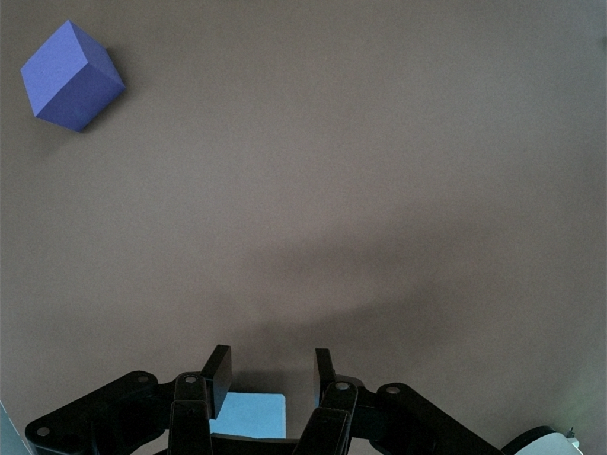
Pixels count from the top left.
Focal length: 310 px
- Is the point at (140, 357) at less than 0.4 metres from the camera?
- Yes
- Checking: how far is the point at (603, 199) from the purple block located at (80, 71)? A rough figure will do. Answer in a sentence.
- It comes to 0.51 metres.
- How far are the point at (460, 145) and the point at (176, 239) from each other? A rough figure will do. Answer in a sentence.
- It comes to 0.24 metres.
